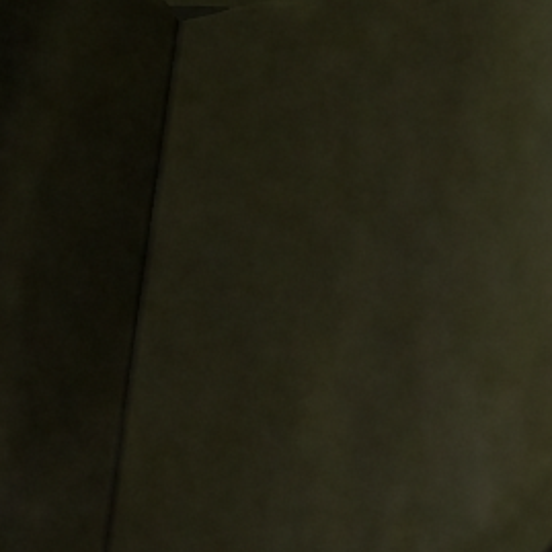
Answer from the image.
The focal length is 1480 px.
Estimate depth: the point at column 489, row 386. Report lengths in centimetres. About 2.9 centimetres.
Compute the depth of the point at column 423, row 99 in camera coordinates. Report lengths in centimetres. About 2.0 centimetres.
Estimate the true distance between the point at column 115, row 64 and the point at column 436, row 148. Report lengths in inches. About 0.2 inches.
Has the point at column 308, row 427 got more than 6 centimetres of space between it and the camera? Nope.
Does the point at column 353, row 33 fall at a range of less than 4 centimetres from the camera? Yep.
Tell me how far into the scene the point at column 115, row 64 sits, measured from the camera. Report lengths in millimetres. About 19 millimetres.
